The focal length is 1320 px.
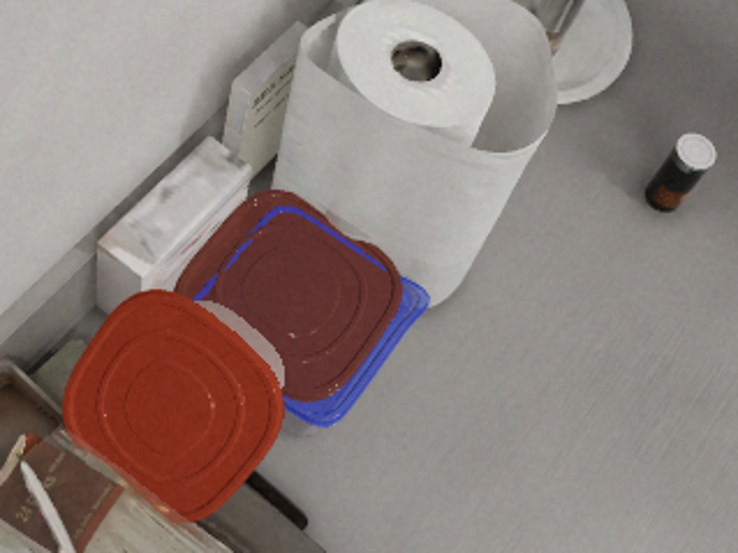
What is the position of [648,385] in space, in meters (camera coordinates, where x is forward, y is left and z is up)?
(1.245, -0.265, -0.103)

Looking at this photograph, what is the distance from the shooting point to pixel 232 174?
1.124 m

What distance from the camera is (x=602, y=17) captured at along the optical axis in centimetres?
143.1

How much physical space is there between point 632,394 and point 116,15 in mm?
622

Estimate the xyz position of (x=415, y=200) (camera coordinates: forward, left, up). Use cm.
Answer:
(107.2, -3.8, 6.2)

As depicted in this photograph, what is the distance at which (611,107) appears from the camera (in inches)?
54.67

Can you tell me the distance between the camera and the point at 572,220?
1.313 m

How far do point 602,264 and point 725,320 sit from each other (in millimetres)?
132

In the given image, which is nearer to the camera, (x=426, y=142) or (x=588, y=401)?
(x=426, y=142)

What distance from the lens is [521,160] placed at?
101.2 cm

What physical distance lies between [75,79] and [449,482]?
19.63 inches

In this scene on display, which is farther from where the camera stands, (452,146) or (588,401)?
(588,401)

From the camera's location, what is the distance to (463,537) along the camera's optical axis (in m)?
1.143

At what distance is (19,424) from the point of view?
1070 mm

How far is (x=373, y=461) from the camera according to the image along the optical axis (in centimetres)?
115.9

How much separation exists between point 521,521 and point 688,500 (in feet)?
0.529
